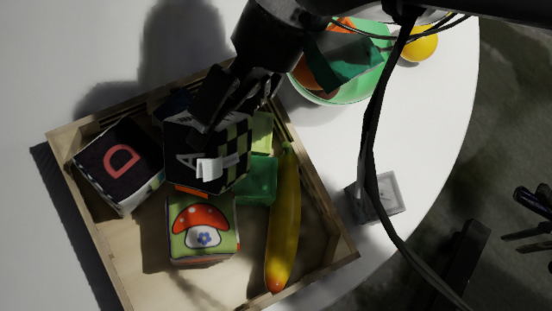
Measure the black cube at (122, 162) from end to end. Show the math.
Physical size ≈ 9.5 cm
Edges: (99, 135), (150, 194)
Apparent size = sqrt((150 - 99)^2 + (194 - 135)^2) = 78 px
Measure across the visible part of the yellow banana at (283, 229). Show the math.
Physical size ≈ 17.9 cm
Edges: (277, 293), (292, 149)
Apparent size = sqrt((292 - 277)^2 + (293 - 149)^2) = 145 px
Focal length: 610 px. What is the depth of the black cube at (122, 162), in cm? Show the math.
Depth = focal length * physical size / apparent size = 610 * 9.5 / 78 = 74.3 cm
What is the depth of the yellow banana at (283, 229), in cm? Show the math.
Depth = focal length * physical size / apparent size = 610 * 17.9 / 145 = 75.3 cm
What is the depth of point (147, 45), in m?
0.823
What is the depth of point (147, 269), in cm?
74.7
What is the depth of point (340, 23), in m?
0.715
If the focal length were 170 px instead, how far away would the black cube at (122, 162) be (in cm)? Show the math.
Depth = focal length * physical size / apparent size = 170 * 9.5 / 78 = 20.7 cm
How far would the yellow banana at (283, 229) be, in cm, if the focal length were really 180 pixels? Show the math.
Depth = focal length * physical size / apparent size = 180 * 17.9 / 145 = 22.2 cm
